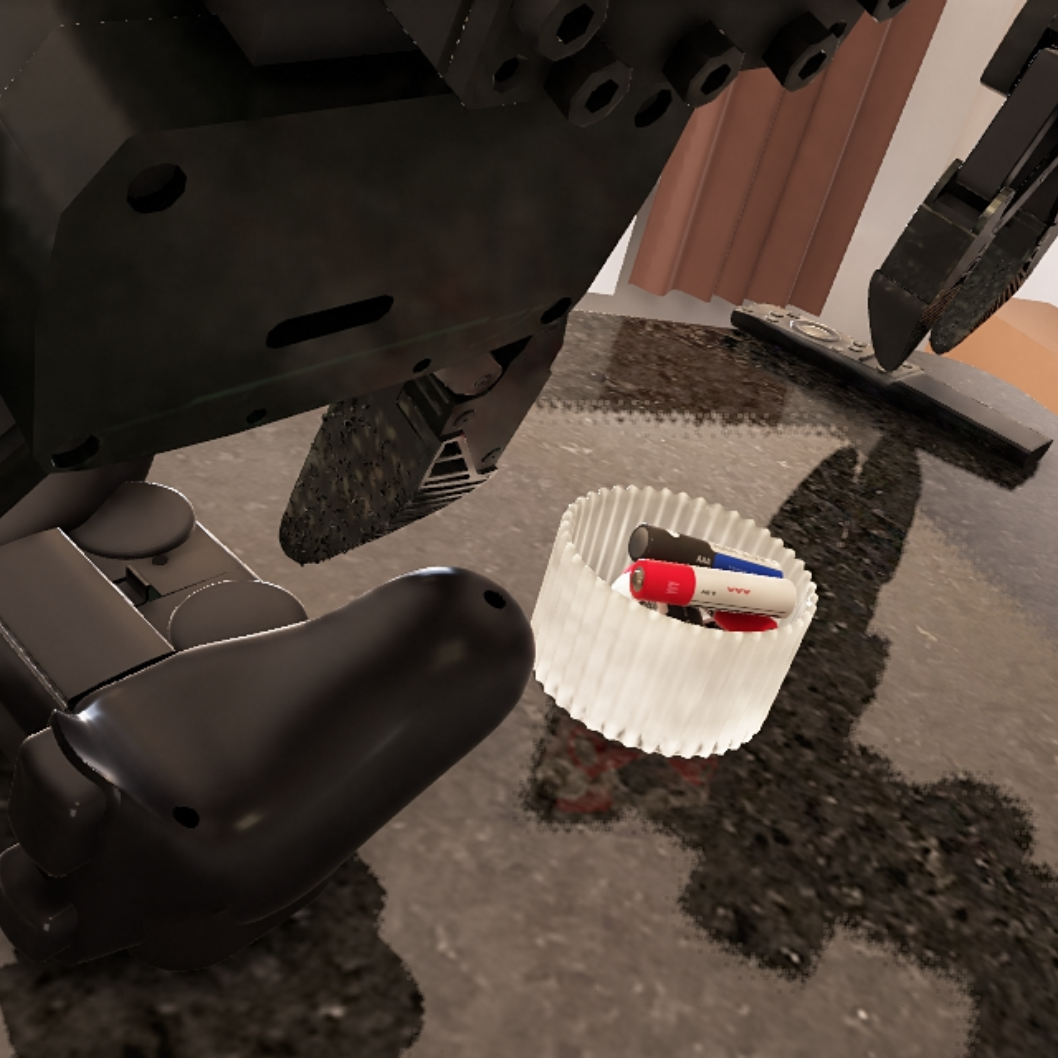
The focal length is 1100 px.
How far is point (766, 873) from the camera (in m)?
0.25
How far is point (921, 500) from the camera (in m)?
0.45
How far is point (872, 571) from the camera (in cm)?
38.5
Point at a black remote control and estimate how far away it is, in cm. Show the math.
Location: (938, 410)
Edges: (744, 305), (1044, 454)
Span in pixels = sqrt((1044 - 744)**2 + (454 - 305)**2) = 335 px
Actual span ~ 16.4 cm
Distance = focal length * actual span / span in pixels = 1100 * 16.4 / 335 = 53.9 cm
